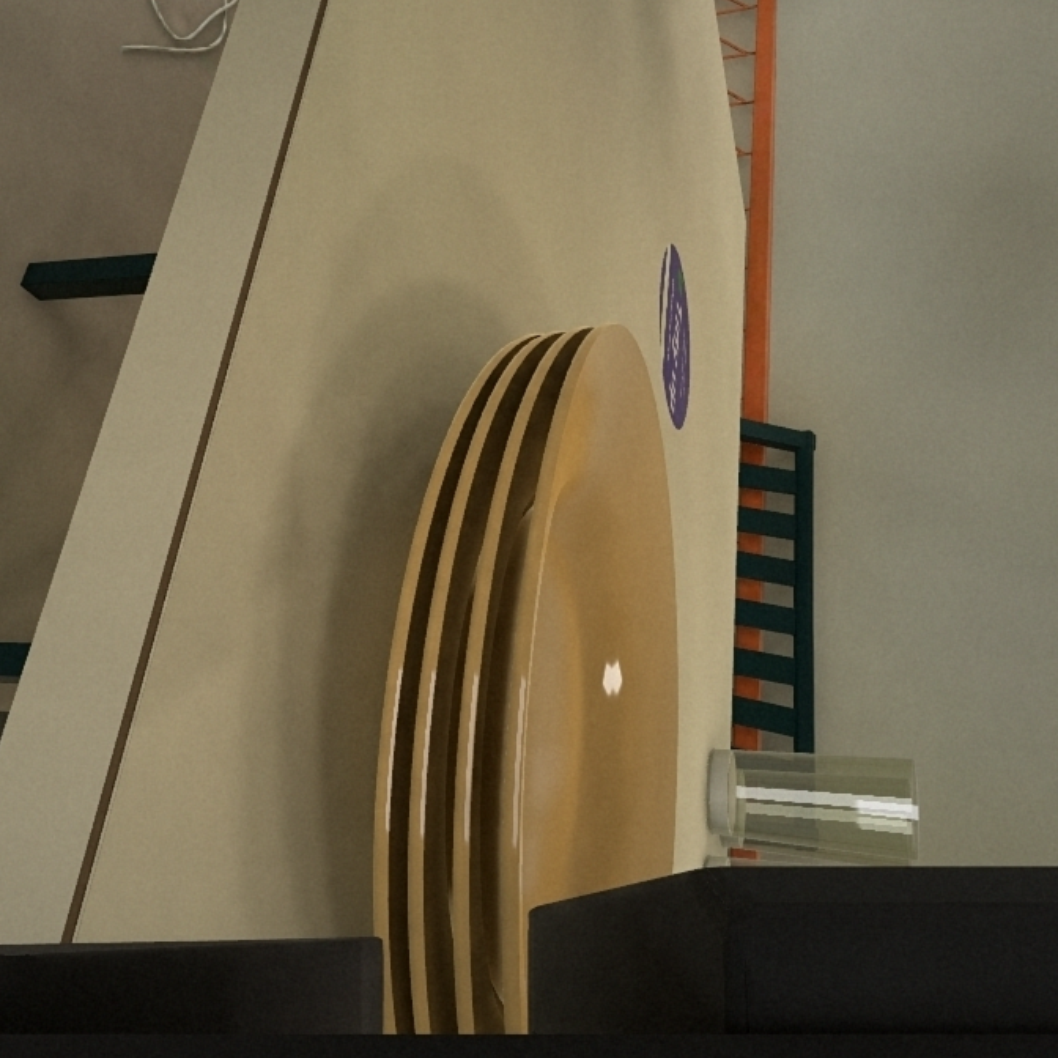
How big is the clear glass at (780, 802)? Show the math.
Real size ≈ 14.6 cm
Opposite edges: (705, 799), (919, 809)
Apparent size = √((919 - 705)² + (809 - 799)²) = 214 px
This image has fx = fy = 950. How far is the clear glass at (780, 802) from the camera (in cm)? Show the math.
Depth = focal length × real size / apparent size = 950 × 14.6 / 214 = 64.8 cm
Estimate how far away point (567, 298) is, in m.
0.378
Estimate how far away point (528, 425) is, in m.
0.189
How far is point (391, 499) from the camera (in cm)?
22.7
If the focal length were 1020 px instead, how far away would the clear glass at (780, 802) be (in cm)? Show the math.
Depth = focal length × real size / apparent size = 1020 × 14.6 / 214 = 69.6 cm
